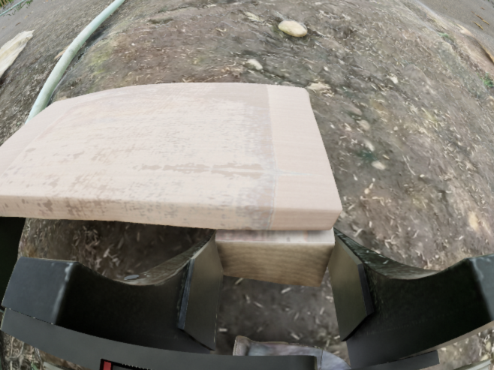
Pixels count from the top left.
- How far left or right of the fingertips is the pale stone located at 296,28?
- right: 4.7 cm
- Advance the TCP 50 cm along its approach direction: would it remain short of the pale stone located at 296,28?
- no
